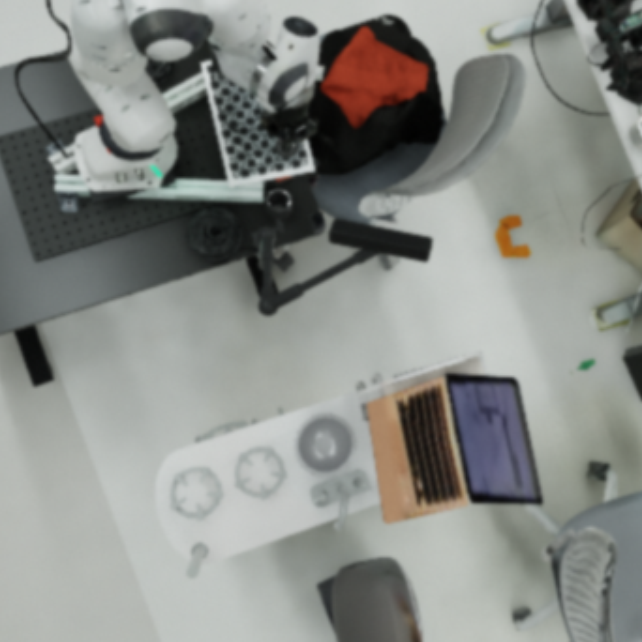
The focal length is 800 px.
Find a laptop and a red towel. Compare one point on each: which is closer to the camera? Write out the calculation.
Laptop: at (430, 487), depth: about 178.6 cm
Red towel: at (363, 83), depth: about 202.3 cm
Depths: 178.6 < 202.3
Closer: laptop
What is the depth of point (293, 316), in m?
2.658
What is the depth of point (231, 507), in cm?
208.9
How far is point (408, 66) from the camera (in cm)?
205.1
